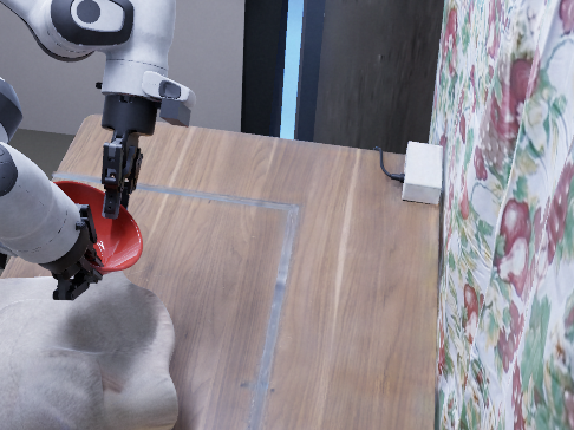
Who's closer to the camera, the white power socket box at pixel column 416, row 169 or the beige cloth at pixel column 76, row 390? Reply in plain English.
Checking the white power socket box at pixel column 416, row 169 against the beige cloth at pixel column 76, row 390, the one with less depth is the beige cloth.
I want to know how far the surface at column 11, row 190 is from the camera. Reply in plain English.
Looking through the camera, the surface at column 11, row 190 is about 3.4 ft away.
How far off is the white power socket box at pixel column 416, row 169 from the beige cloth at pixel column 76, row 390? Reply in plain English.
A string stretched from the beige cloth at pixel column 76, row 390 to the white power socket box at pixel column 416, row 169 would measure 2.8 ft.
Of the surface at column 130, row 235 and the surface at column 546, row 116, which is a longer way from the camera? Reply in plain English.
Depth comparison of the surface at column 130, row 235 and the surface at column 546, row 116: the farther is the surface at column 130, row 235.
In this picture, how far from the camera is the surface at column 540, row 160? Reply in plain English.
Relative to the camera, the surface at column 540, row 160 sits at a depth of 3.0 ft.
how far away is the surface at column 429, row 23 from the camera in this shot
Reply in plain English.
The z-distance from the camera to the surface at column 429, row 23 is 10.4 ft.
